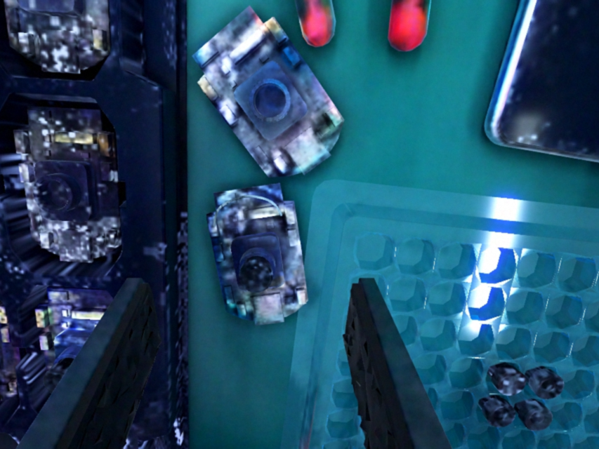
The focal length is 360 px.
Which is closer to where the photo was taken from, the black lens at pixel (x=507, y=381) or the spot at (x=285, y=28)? the spot at (x=285, y=28)
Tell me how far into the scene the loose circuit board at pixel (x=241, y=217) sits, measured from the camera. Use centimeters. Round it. about 16 centimeters
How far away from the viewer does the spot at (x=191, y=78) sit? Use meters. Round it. about 0.15 meters
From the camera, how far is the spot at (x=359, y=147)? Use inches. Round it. about 6 inches
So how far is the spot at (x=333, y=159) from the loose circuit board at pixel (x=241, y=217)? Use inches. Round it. about 2 inches
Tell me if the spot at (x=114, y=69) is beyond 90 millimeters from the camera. yes
